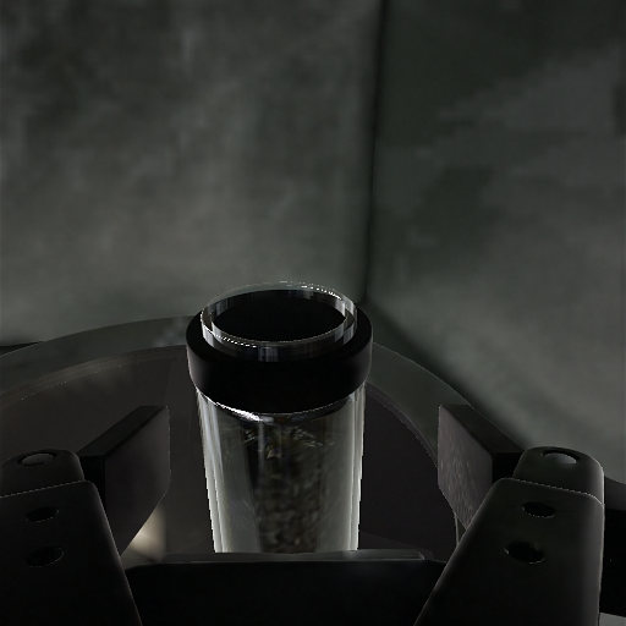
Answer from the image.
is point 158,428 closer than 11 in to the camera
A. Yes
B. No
A
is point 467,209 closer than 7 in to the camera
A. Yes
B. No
B
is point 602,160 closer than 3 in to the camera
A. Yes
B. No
B
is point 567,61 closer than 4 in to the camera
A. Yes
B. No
B
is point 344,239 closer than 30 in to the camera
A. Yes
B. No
A
